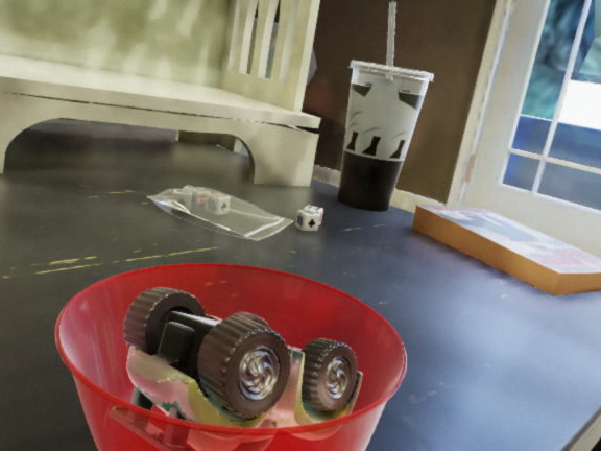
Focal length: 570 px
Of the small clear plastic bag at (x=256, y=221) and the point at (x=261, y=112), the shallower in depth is the small clear plastic bag at (x=256, y=221).
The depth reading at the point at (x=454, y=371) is 29.8 centimetres.
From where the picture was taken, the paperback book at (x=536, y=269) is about 45.8 centimetres away.
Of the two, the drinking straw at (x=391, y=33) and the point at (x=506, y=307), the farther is the drinking straw at (x=391, y=33).
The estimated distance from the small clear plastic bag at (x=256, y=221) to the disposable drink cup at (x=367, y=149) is 19.1 centimetres.
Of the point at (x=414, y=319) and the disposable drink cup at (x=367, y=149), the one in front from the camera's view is the point at (x=414, y=319).
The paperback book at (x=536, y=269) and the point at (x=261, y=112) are 34.2 centimetres apart.
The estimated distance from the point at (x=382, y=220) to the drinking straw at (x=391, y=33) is 20.5 centimetres.
